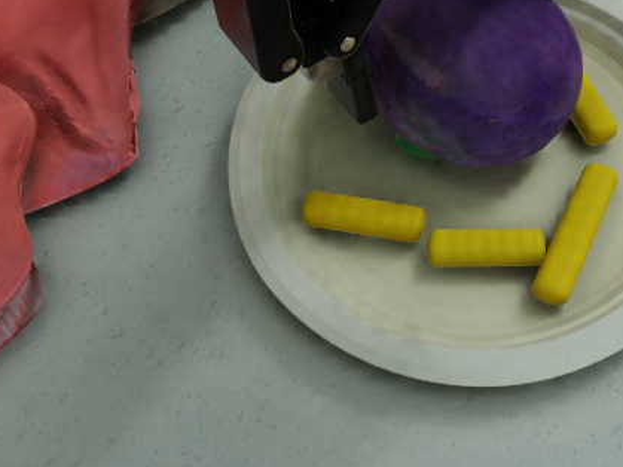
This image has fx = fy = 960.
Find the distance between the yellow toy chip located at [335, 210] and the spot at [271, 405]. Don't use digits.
seven centimetres
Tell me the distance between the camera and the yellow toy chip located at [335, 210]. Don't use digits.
thirty-three centimetres
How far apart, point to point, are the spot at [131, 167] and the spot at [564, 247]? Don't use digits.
sixteen centimetres
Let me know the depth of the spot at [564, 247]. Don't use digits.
thirty-one centimetres
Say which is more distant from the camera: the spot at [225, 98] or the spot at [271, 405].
the spot at [225, 98]
